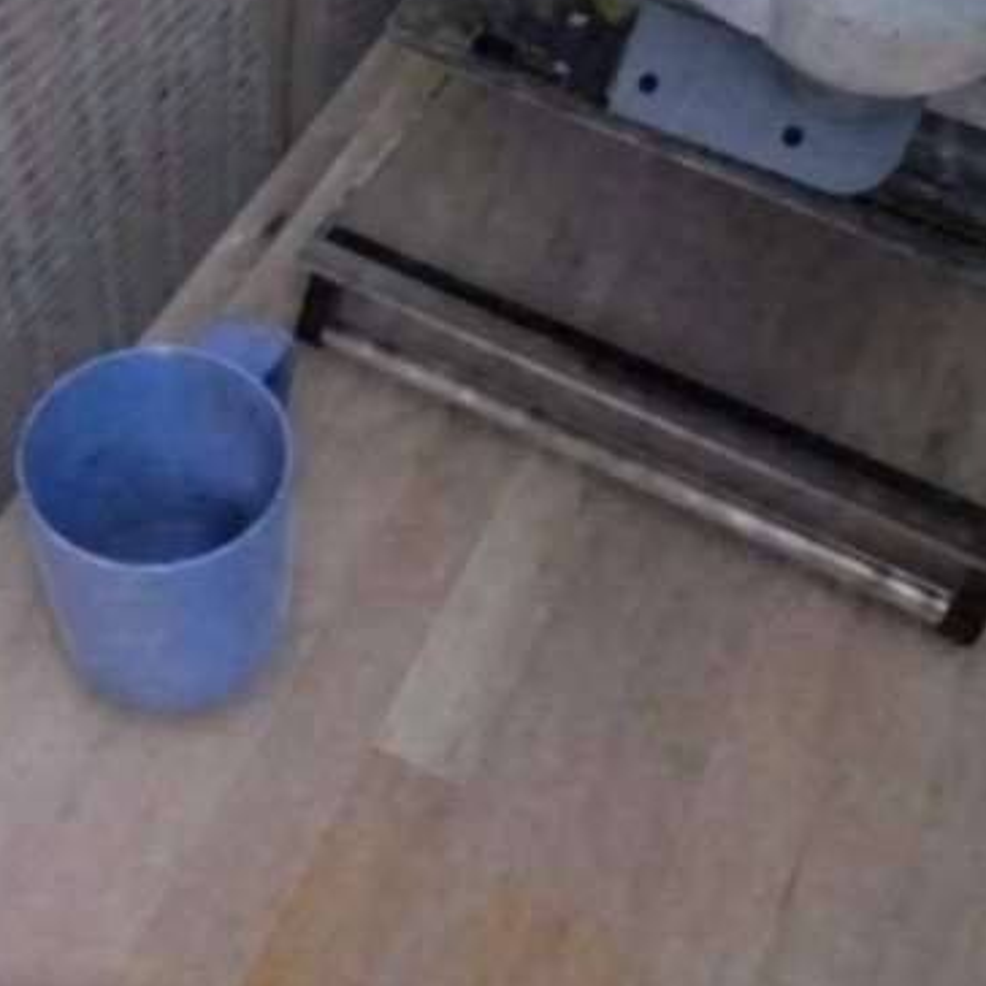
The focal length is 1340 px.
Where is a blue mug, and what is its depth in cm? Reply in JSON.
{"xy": [144, 578], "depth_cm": 37.9}
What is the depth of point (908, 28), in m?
0.294
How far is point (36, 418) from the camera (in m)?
0.404
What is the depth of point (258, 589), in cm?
41.2
